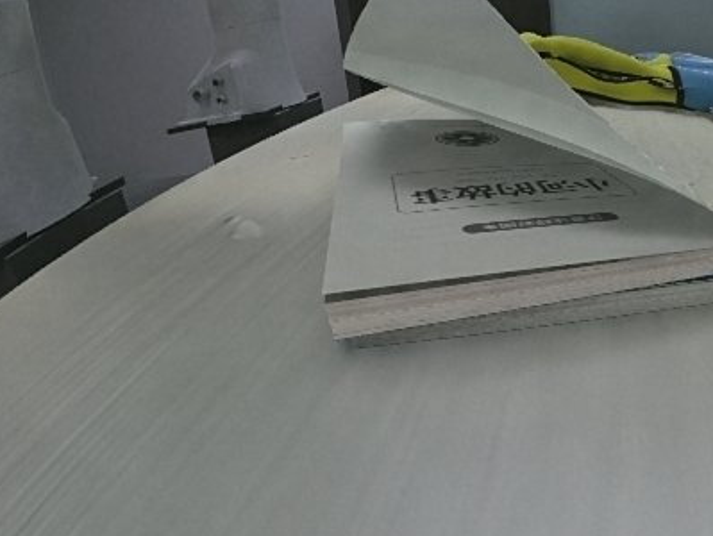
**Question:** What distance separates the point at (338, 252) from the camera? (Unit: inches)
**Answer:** 6.1

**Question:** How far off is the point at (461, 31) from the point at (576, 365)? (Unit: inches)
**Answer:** 3.8

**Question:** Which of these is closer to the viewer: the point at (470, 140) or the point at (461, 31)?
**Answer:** point at (461, 31)

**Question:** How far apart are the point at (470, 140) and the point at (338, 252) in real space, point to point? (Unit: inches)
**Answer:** 5.5

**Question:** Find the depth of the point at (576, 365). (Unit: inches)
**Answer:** 4.8

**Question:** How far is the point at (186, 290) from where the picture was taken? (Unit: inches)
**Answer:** 7.9

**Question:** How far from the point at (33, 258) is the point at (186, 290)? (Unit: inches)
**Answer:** 9.9

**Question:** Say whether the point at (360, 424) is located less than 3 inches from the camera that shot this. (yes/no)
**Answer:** no

